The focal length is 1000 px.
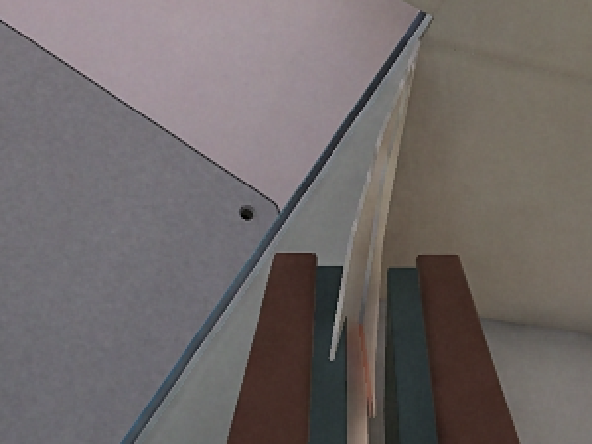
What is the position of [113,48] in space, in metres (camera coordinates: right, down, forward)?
(-0.219, -0.209, 1.208)

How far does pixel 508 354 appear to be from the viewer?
14.6 centimetres

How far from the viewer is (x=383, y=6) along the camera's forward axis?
54.16 inches

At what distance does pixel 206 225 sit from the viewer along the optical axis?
2.246 feet

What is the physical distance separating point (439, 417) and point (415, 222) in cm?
5.4

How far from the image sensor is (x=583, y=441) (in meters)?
0.142

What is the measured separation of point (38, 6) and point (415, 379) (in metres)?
1.194

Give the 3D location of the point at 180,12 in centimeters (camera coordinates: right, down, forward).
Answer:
(-14.5, -26.4, 126.3)

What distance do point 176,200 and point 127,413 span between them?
153 millimetres

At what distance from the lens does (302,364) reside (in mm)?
85

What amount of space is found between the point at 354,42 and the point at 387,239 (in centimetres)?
122.2

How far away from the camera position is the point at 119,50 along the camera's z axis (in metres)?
1.209

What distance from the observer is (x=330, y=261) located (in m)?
0.180

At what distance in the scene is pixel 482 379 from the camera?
8.2 centimetres

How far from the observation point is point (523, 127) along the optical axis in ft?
0.387

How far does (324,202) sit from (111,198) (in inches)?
19.85

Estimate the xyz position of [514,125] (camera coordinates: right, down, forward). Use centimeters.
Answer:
(2.6, -1.2, 11.8)
